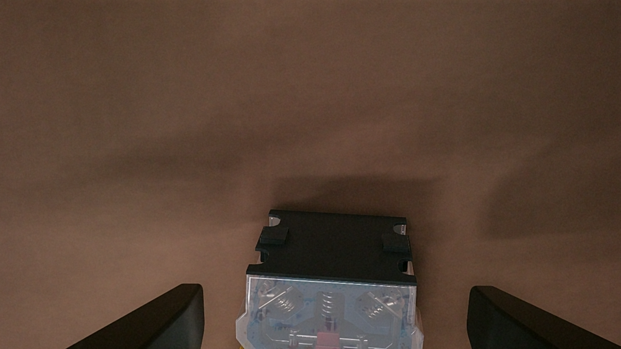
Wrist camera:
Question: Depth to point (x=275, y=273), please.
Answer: 10.3 centimetres

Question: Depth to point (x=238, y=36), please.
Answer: 11.4 centimetres

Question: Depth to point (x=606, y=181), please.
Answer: 12.0 centimetres

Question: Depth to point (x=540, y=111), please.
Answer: 11.4 centimetres

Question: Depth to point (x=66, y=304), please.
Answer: 14.9 centimetres

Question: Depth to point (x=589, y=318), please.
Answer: 13.5 centimetres

